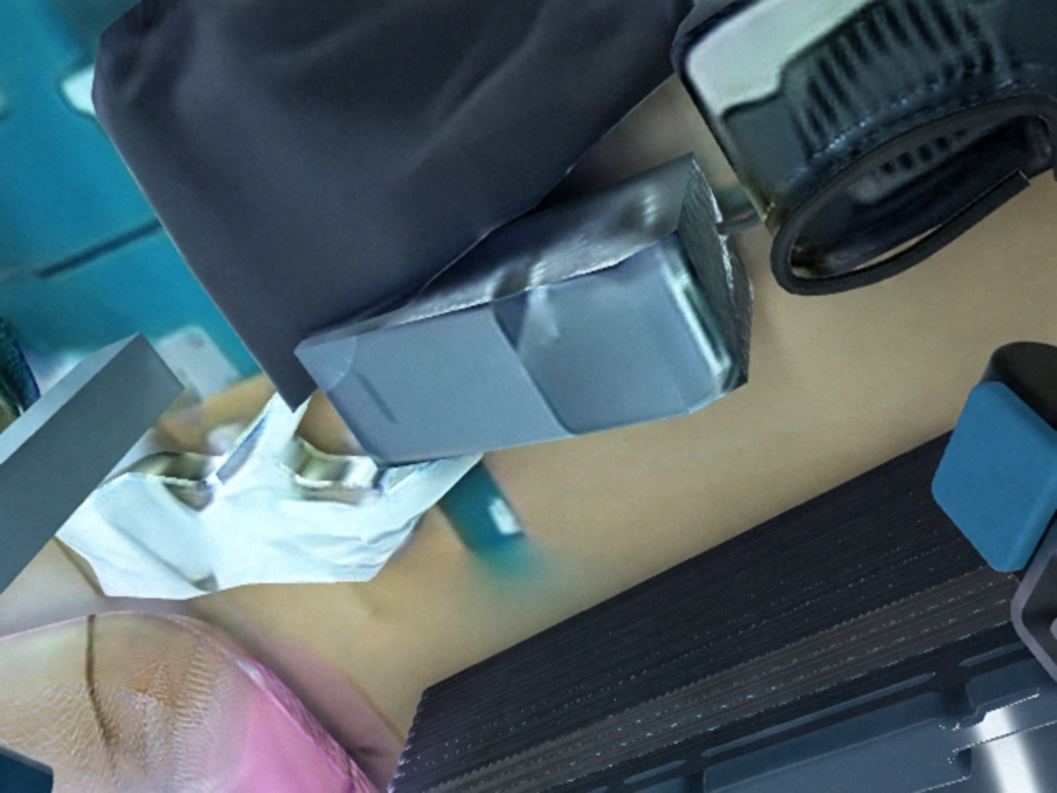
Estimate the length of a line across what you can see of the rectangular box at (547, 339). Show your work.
True span ≈ 13.6 cm
Endpoints: (344, 421), (743, 261)
Apparent span = √((743 − 344)² + (421 − 261)²) = 430 px
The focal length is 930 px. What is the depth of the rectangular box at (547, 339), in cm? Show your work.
Depth = focal length × true span ÷ apparent span = 930 × 13.6 ÷ 430 = 29.4 cm
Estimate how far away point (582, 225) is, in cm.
26.6
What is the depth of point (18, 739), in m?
0.403
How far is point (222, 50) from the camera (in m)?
0.244
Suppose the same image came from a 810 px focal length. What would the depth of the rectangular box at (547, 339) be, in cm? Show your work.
Depth = focal length × true span ÷ apparent span = 810 × 13.6 ÷ 430 = 25.6 cm
